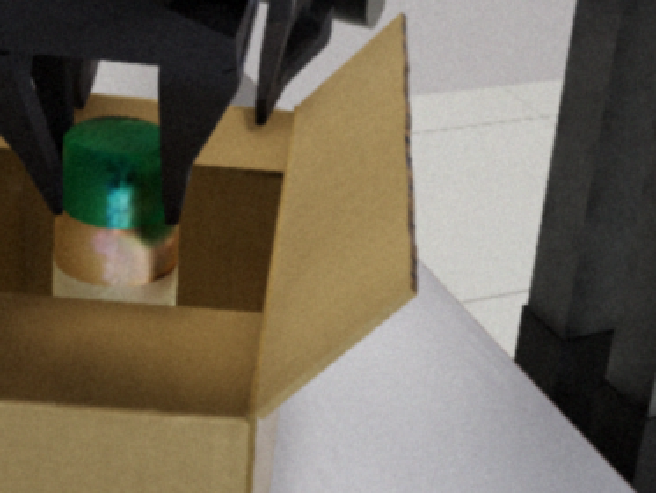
### Tell me the distance from the camera to the spot at pixel (241, 398). No need to be exact.
~34 centimeters

### Does the camera see the spot at pixel (176, 389) from a shorter distance than the spot at pixel (598, 314)?
Yes

### Give me the direct distance from the spot at pixel (241, 398) to the spot at pixel (598, 314). No need to be exact.
~61 centimeters

